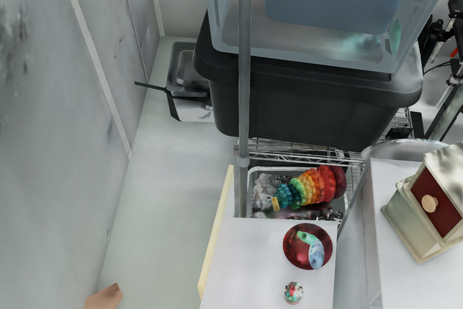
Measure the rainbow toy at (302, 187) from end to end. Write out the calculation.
Physical span ≈ 28.9 cm
Edge pixels: (273, 194), (346, 178)
Span in the image = √((346 − 273)² + (194 − 178)²) = 75 px
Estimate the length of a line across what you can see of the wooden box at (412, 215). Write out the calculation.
Physical span ≈ 18.3 cm
Edge pixels: (395, 190), (440, 253)
Span in the image = √((440 − 395)² + (253 − 190)²) = 77 px
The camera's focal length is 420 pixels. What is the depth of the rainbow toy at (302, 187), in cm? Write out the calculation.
Distance from the camera = focal length × physical span / span in the image = 420 × 28.9 / 75 = 161.8 cm
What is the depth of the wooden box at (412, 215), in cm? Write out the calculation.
Distance from the camera = focal length × physical span / span in the image = 420 × 18.3 / 77 = 99.8 cm
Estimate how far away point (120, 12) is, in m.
1.797
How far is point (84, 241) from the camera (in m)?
1.540
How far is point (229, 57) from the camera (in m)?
0.994
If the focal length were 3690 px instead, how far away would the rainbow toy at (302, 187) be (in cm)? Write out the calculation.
Distance from the camera = focal length × physical span / span in the image = 3690 × 28.9 / 75 = 1421.9 cm
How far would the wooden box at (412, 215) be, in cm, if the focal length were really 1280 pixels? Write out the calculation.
Distance from the camera = focal length × physical span / span in the image = 1280 × 18.3 / 77 = 304.2 cm
